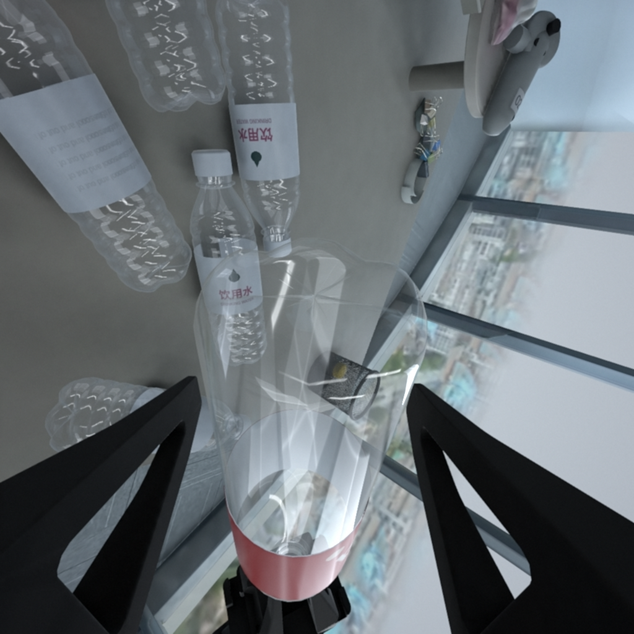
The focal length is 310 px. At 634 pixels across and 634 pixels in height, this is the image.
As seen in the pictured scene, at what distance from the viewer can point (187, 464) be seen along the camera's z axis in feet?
4.763

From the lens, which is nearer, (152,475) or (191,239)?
(152,475)

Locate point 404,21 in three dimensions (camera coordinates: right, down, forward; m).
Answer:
(0.121, -0.409, 0.434)

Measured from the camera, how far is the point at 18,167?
0.641 feet

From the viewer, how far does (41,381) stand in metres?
0.244

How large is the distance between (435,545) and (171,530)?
187.1 centimetres

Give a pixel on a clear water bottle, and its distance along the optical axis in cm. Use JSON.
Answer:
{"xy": [136, 228], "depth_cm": 20.8}

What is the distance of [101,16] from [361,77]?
307 millimetres

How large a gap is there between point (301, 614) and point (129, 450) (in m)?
0.291

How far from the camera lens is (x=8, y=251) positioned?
0.672 ft

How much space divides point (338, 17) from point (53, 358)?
1.445ft

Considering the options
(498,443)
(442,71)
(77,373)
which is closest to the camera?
(498,443)

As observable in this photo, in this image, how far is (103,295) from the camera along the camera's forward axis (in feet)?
0.844

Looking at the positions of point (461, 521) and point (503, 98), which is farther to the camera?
point (503, 98)

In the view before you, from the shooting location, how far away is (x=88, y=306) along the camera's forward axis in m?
0.251

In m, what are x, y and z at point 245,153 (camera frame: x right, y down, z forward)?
(-0.064, -0.145, 0.279)

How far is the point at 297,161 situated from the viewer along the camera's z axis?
298 mm

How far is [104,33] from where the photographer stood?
205mm
